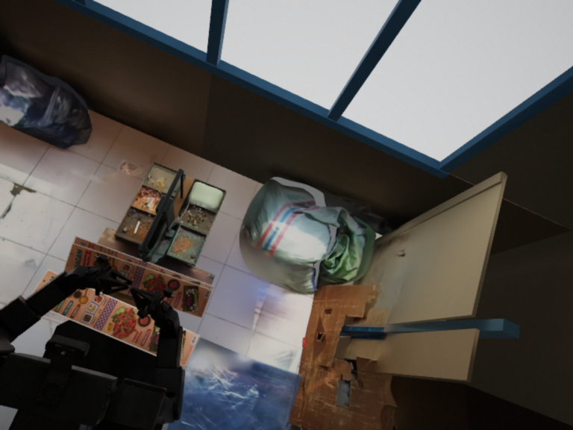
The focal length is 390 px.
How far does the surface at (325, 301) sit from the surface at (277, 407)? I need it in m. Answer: 0.63
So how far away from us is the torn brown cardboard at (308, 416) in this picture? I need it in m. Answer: 2.06
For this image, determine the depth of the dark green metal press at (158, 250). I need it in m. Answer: 1.61
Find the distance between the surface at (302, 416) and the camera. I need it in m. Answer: 2.09
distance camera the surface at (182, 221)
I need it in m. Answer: 1.68
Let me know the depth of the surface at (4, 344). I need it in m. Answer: 1.04
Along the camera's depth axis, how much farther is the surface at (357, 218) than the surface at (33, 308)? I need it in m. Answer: 1.05
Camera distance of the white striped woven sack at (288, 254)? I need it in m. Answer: 2.19
